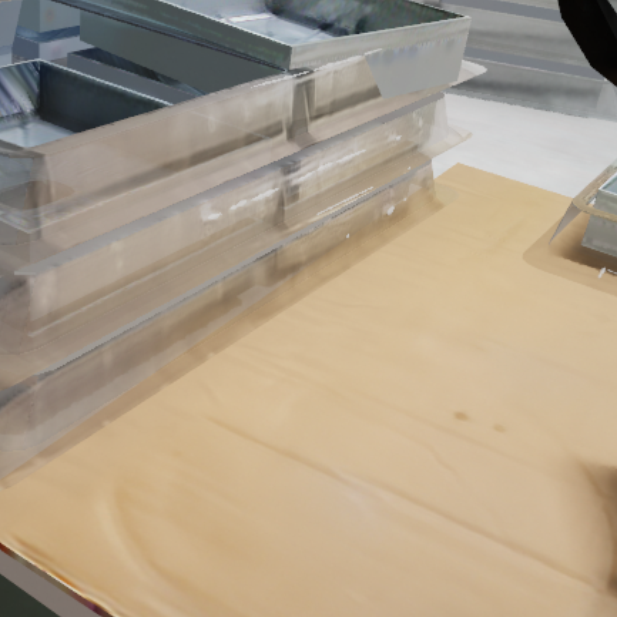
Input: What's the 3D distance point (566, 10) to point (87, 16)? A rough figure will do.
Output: 33 cm
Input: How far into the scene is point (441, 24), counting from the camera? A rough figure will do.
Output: 44 cm
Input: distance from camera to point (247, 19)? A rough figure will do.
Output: 50 cm
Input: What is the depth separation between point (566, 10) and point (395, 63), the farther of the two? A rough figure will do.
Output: 27 cm
